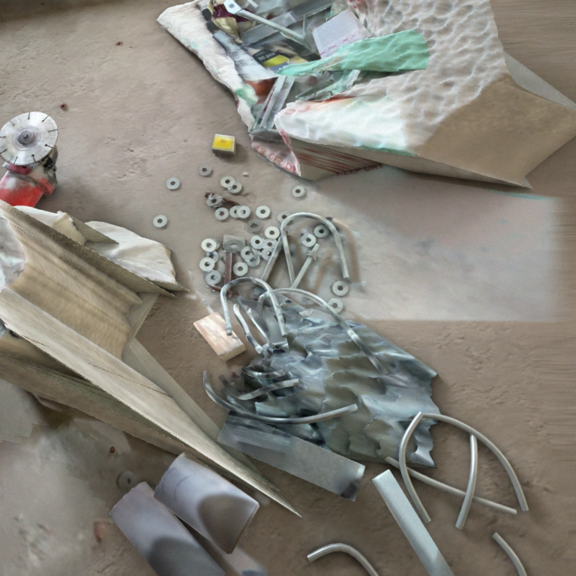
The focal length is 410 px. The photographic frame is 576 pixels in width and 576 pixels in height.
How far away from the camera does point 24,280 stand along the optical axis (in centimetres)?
54.9

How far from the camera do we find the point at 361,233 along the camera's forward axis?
2.471 ft

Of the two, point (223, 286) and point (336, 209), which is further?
point (336, 209)

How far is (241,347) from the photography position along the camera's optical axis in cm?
65.7

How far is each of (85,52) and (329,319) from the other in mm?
819

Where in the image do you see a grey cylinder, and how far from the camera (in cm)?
[196,489], 55.1 cm

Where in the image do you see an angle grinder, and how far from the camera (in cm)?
[22, 178], 73.9 cm

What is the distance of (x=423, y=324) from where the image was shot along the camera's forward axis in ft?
2.269

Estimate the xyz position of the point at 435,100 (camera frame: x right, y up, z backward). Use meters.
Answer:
(0.250, 0.319, -0.703)

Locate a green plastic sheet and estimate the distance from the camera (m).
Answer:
(391, 52), 0.751 m

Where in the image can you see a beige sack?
(88, 341)

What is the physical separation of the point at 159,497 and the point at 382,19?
0.918m

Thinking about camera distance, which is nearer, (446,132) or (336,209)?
(446,132)

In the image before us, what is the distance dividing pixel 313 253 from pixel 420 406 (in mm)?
300

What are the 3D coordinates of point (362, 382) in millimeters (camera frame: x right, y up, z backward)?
(115, -145, -637)

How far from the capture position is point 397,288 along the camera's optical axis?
2.345 feet

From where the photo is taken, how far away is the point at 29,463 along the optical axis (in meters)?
0.634

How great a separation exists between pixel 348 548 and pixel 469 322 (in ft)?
1.284

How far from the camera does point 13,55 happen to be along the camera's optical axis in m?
0.932

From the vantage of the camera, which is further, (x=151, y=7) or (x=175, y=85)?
(x=151, y=7)

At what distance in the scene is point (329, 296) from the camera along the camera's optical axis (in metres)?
0.713
